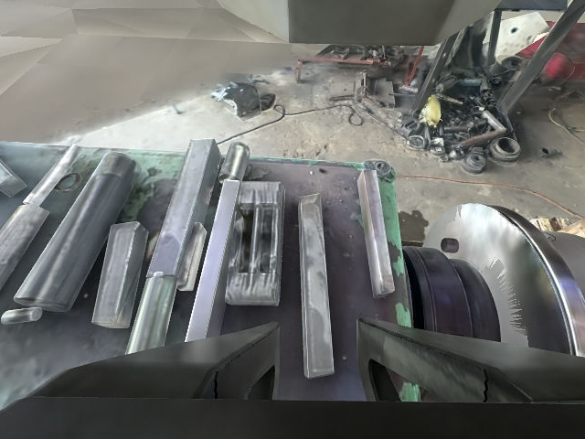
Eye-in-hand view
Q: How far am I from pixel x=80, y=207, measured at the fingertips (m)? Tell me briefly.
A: Straight-line range from the fingertips to pixel x=80, y=207: 0.138 metres.
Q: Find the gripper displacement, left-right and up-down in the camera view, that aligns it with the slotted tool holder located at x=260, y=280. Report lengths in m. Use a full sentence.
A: To line the gripper up with the slotted tool holder, it should move 0.026 metres left and 0.014 metres up.
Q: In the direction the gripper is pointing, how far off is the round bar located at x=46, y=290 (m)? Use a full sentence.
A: Along the tool axis, the round bar located at x=46, y=290 sits beyond the tool tip by 0.016 metres.
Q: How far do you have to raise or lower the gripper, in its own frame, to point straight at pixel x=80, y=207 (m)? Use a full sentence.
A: The up/down move of the end effector in its own frame that lines it up with pixel x=80, y=207 is 0.048 metres up.
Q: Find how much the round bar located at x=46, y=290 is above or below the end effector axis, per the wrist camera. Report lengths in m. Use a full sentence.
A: In the end effector's frame, the round bar located at x=46, y=290's up/down displacement from the approach line is 0.012 metres up.
